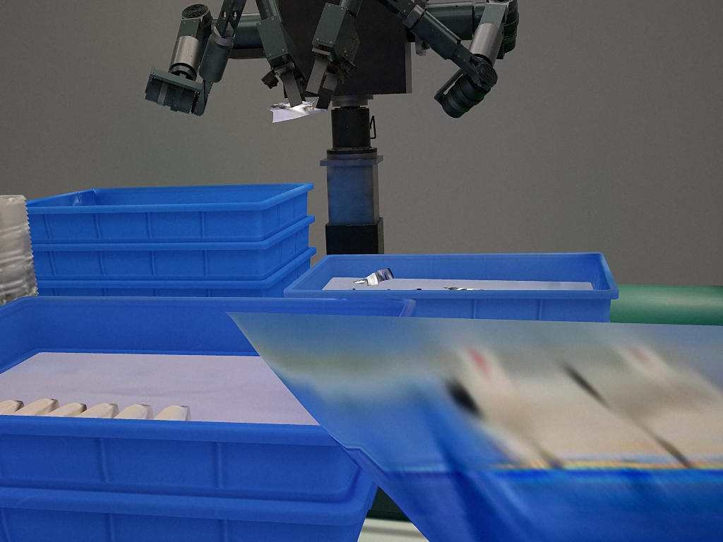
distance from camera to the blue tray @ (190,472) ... 68 cm.
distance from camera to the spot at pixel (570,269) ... 164 cm.
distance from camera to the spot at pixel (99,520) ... 71 cm.
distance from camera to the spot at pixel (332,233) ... 207 cm.
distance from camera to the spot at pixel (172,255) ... 148 cm.
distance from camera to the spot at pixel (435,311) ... 137 cm.
